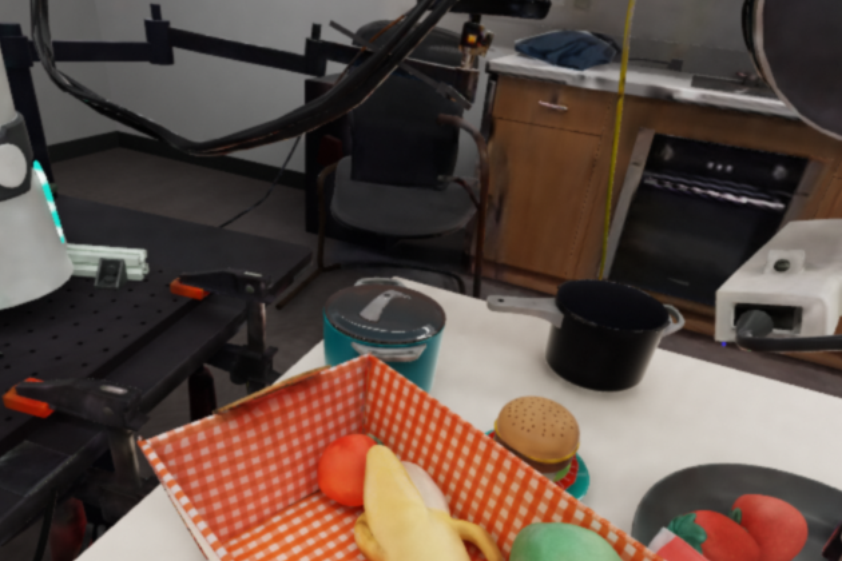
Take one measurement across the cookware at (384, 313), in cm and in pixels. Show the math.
Actual size ≈ 11.1 cm
Opposite edges: (324, 313), (444, 313)
Size in the image = 444 - 324 = 120 px
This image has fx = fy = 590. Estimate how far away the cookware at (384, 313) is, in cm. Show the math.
Depth = focal length * actual size / size in the image = 590 * 11.1 / 120 = 54.6 cm
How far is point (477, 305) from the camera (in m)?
0.759
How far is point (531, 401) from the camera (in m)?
0.478
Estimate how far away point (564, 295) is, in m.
0.653
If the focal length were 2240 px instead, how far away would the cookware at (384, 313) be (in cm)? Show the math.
Depth = focal length * actual size / size in the image = 2240 * 11.1 / 120 = 207.2 cm
